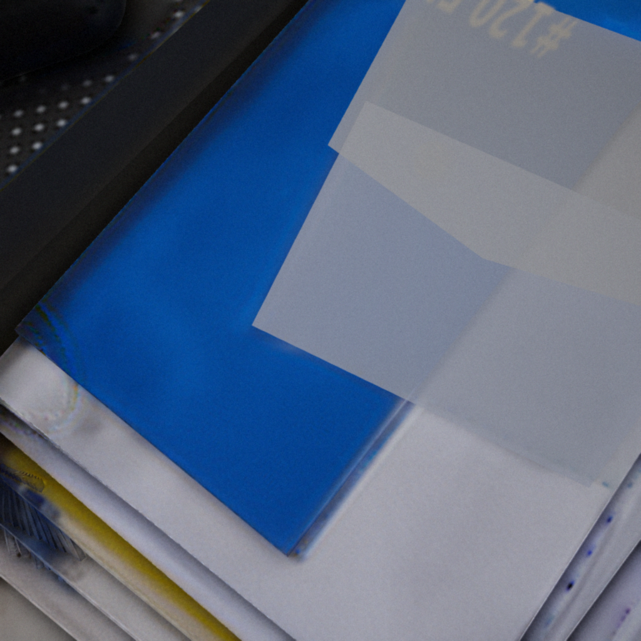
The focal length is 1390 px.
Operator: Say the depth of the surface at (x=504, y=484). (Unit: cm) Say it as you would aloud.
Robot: thirty centimetres
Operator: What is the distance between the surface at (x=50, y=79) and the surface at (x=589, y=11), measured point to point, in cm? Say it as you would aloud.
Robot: fourteen centimetres
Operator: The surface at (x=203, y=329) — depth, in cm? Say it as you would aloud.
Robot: thirty-three centimetres
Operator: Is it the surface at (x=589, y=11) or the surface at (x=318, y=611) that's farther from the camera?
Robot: the surface at (x=589, y=11)
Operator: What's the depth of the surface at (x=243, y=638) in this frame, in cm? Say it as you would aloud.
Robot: thirty-one centimetres
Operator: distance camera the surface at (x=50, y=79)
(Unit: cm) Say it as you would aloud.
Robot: thirty-three centimetres
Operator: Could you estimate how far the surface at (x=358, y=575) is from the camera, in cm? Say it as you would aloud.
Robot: thirty centimetres
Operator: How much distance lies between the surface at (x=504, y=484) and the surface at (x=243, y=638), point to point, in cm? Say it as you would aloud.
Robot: seven centimetres
